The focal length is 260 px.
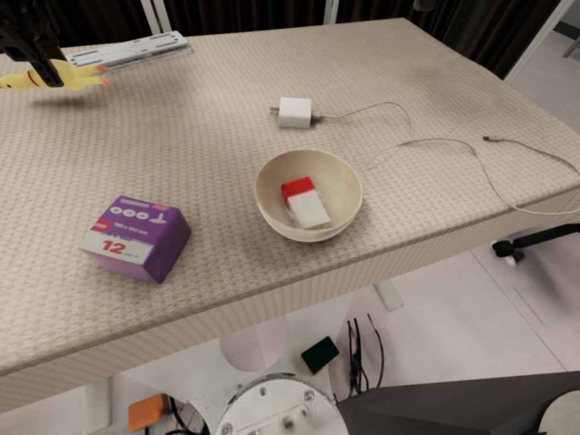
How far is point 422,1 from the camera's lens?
0.28 metres

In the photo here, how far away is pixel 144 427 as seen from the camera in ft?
2.38

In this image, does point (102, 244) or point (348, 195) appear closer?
point (102, 244)

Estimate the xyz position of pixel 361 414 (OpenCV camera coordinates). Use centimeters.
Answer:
(14.5, 40.4, 52.8)

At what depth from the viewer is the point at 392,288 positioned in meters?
0.98

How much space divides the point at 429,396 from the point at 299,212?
373 mm

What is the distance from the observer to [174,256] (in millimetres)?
268

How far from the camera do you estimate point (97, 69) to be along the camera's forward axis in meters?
0.40

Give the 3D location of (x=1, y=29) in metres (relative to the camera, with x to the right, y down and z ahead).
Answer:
(-0.324, -0.211, 0.290)

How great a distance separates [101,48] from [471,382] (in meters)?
0.85

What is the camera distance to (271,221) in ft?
0.82

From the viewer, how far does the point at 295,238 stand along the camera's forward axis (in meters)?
0.26

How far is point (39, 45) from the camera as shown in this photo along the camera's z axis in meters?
0.34

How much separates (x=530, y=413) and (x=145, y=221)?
37.7cm

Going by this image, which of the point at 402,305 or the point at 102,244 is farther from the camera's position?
the point at 402,305

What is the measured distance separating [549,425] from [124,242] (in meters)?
0.38

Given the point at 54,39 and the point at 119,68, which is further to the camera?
the point at 119,68
